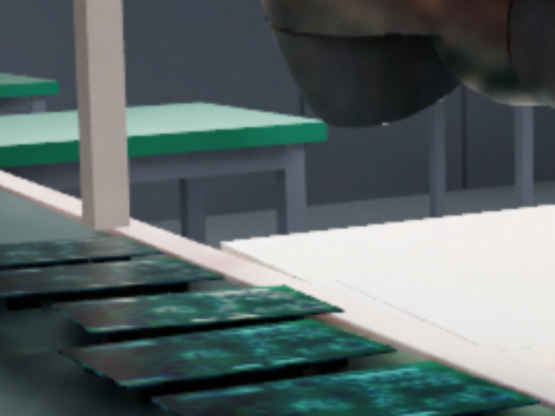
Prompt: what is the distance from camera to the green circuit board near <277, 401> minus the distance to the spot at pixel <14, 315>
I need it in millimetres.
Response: -269 mm

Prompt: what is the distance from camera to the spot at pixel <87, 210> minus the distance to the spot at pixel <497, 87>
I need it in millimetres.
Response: 780 mm

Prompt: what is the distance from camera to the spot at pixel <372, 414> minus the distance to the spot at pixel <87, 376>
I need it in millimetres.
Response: -124 mm

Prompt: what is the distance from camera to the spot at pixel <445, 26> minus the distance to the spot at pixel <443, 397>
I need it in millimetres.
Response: -184 mm

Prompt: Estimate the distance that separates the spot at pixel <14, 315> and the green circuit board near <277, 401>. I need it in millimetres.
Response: 331 mm

